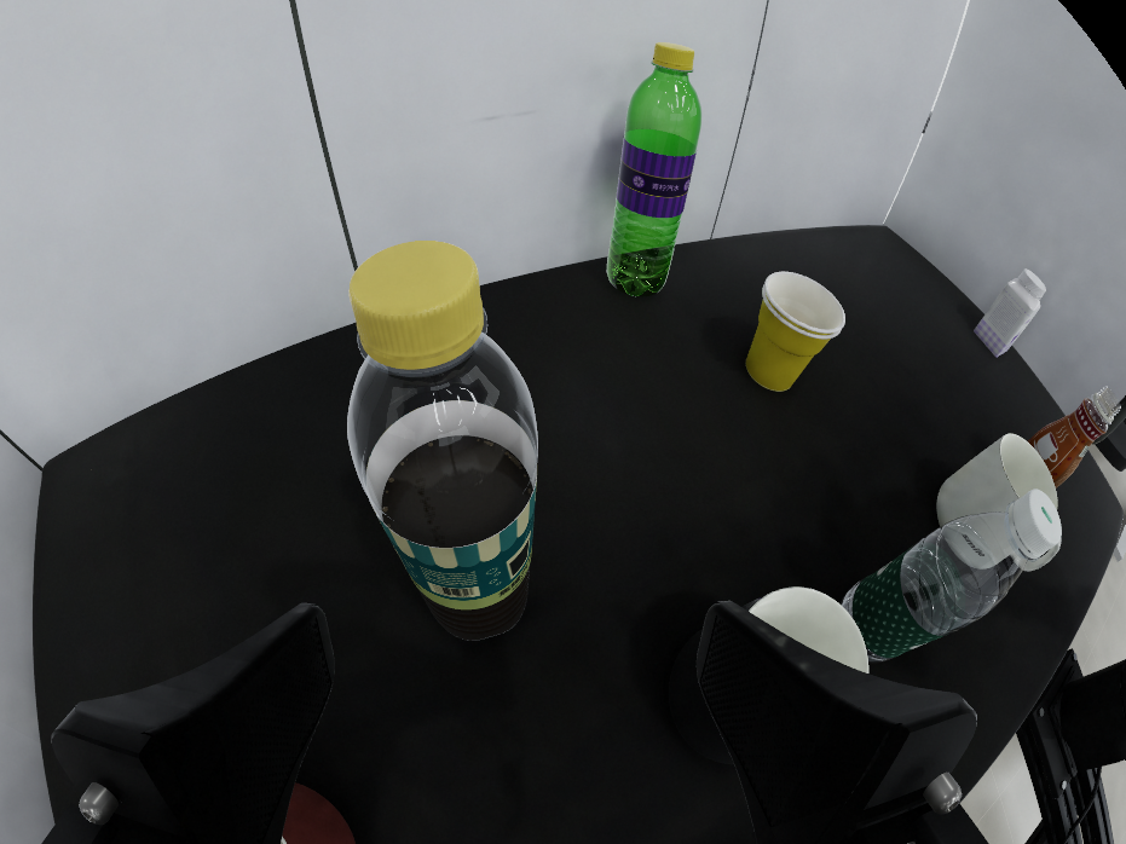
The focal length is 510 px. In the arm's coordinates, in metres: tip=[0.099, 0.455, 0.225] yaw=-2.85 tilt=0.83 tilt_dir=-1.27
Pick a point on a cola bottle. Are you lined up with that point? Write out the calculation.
Cola bottle: at (449, 425)
Going straight down, the gripper lands at: (515, 705)
Offset right in the image ≈ -0.016 m
Offset up in the image ≈ 0.048 m
Image right, in the arm's axes = (cos(yaw), sin(yaw)) = (cos(-2.85), sin(-2.85)) = (-0.958, -0.287)
Image up, in the arm's axes = (-sin(yaw), cos(yaw)) = (0.287, -0.958)
Move = offset right × image right + offset up × image up = -0.016 × (-0.958, -0.287) + 0.048 × (0.287, -0.958) = (0.029, -0.041) m
New position = tip + move = (0.099, 0.455) + (0.029, -0.041) = (0.128, 0.414) m
Distance to move = √(0.029² + (-0.041)²) = 0.050 m
Lined up (within 0.02 m)? 0.050 ≥ 0.02, so no
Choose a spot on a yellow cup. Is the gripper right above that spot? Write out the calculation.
Yellow cup: at (820, 312)
Going straight down, the gripper lands at: (515, 705)
Offset right in the image ≈ 0.264 m
Offset up in the image ≈ 0.280 m
Image right, in the arm's axes = (cos(yaw), sin(yaw)) = (cos(-2.85), sin(-2.85)) = (-0.958, -0.287)
Image up, in the arm's axes = (-sin(yaw), cos(yaw)) = (0.287, -0.958)
Move = offset right × image right + offset up × image up = 0.264 × (-0.958, -0.287) + 0.280 × (0.287, -0.958) = (-0.173, -0.344) m
New position = tip + move = (0.099, 0.455) + (-0.173, -0.344) = (-0.074, 0.111) m
Distance to move = √((-0.173)² + (-0.344)²) = 0.385 m
Lined up (within 0.02 m)? 0.385 ≥ 0.02, so no
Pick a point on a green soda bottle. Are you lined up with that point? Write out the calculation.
Green soda bottle: at (673, 111)
Going straight down, the gripper lands at: (515, 705)
Offset right in the image ≈ 0.121 m
Offset up in the image ≈ 0.356 m
Image right, in the arm's axes = (cos(yaw), sin(yaw)) = (cos(-2.85), sin(-2.85)) = (-0.958, -0.287)
Image up, in the arm's axes = (-sin(yaw), cos(yaw)) = (0.287, -0.958)
Move = offset right × image right + offset up × image up = 0.121 × (-0.958, -0.287) + 0.356 × (0.287, -0.958) = (-0.014, -0.376) m
New position = tip + move = (0.099, 0.455) + (-0.014, -0.376) = (0.085, 0.079) m
Distance to move = √((-0.014)² + (-0.376)²) = 0.376 m
Lined up (within 0.02 m)? 0.376 ≥ 0.02, so no
